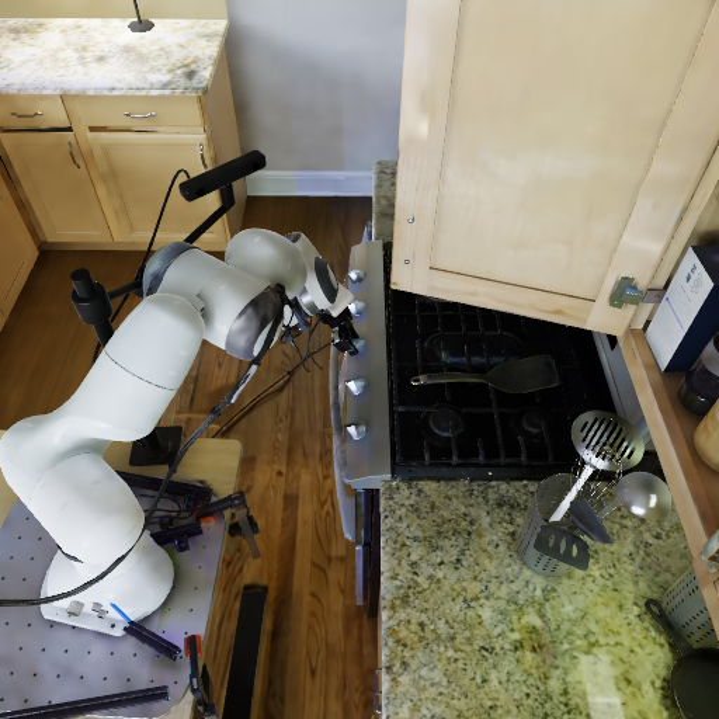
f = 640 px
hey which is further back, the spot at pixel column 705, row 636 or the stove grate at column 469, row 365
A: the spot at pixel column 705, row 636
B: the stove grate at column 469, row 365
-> B: the stove grate at column 469, row 365
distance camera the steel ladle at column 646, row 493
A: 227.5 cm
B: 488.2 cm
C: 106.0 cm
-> C: 106.0 cm
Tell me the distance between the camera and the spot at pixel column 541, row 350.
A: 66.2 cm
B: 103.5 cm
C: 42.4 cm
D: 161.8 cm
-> D: 161.8 cm
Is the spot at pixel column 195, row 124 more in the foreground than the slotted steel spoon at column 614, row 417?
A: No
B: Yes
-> A: No
